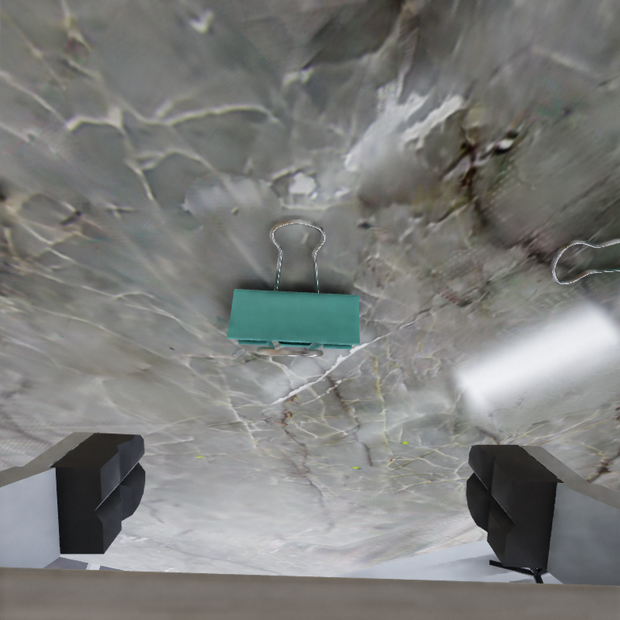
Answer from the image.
1. What's the z-distance of the point at (567,52) from the camera?
9.0 cm
2. the point at (173,504) vs the teal binder clip located at (260,328), which is further away
The point at (173,504)
3. what depth is the point at (612,130) at
10.2 cm
4. The point at (295,73) — depth?
9.5 cm
5. Is the point at (164,153) more distant from the camera than 8.6 cm?
Yes
6. depth from camera for the point at (613,138)
10.3 cm
7. How much is the distance from the teal binder clip located at (260,328) to the point at (567,52)?
11.8 cm
8. Does the point at (229,44) sit beyond the 5 cm mark from the camera?
Yes
